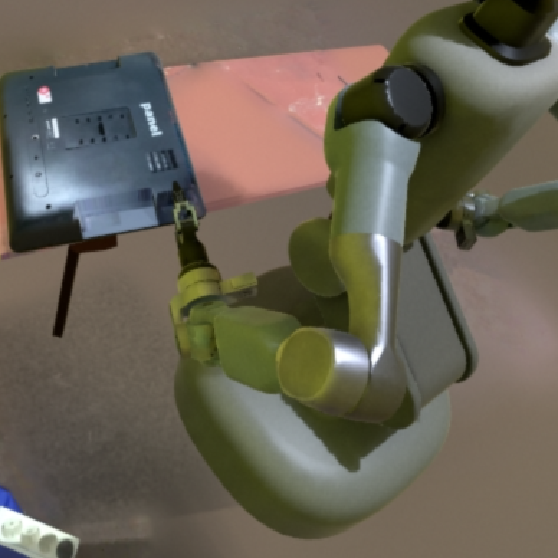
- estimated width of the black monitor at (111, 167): 1.1 ft
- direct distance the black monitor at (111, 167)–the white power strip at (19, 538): 2.3 ft
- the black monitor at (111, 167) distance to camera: 4.2 ft
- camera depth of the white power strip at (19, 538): 4.2 ft
